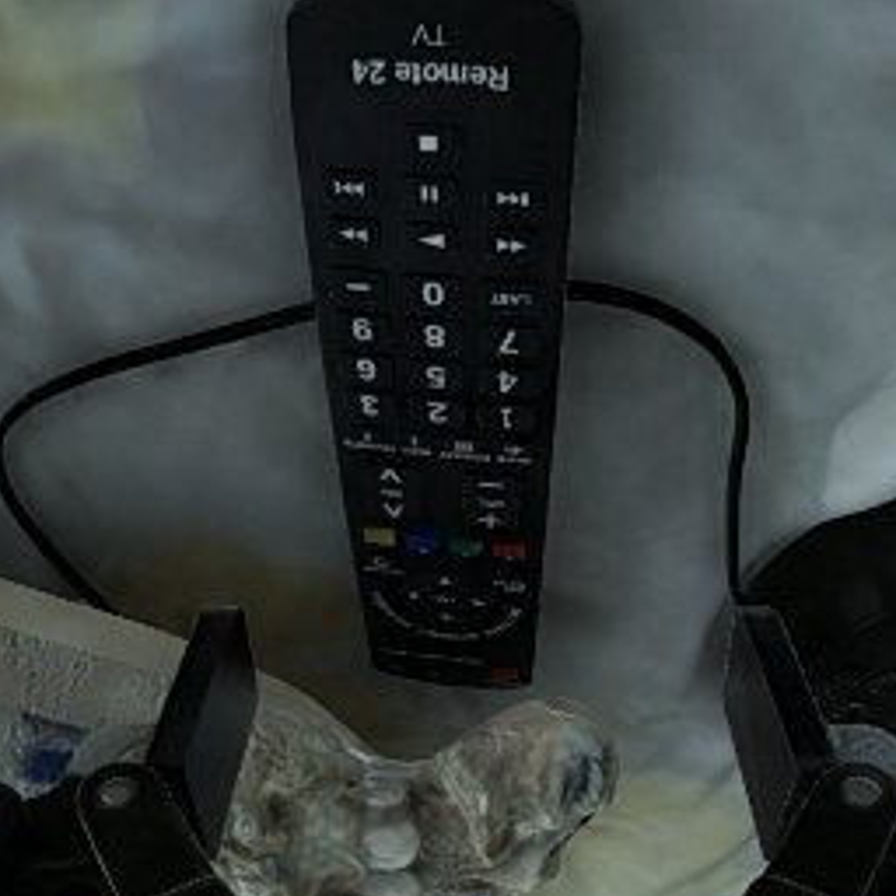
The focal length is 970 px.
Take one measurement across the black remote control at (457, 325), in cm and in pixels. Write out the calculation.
True span ~ 4.9 cm
Edge pixels: (319, 325), (563, 325)
Span in the image = 563 - 319 = 244 px
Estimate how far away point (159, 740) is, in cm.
11.8
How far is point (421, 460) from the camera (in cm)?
21.4
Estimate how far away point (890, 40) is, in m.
0.16
